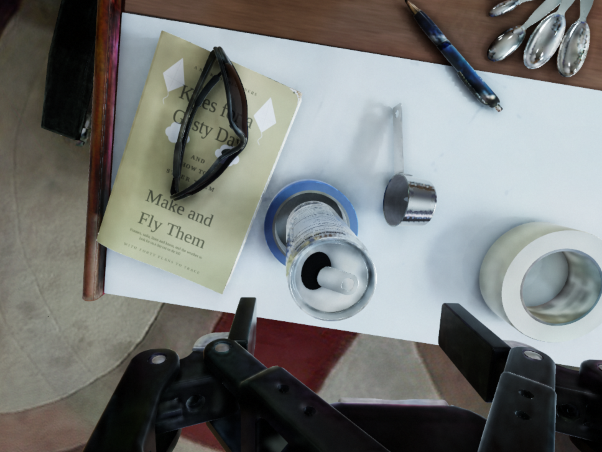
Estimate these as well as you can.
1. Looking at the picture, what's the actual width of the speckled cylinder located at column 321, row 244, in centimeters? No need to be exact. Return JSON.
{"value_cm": 5}
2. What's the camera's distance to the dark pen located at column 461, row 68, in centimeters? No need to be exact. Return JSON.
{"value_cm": 31}
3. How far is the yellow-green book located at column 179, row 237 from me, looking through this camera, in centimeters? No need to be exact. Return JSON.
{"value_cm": 32}
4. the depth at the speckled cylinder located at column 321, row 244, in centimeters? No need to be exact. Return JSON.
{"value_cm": 20}
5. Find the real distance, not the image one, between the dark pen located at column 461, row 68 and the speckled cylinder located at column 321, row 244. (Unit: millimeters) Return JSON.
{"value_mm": 245}
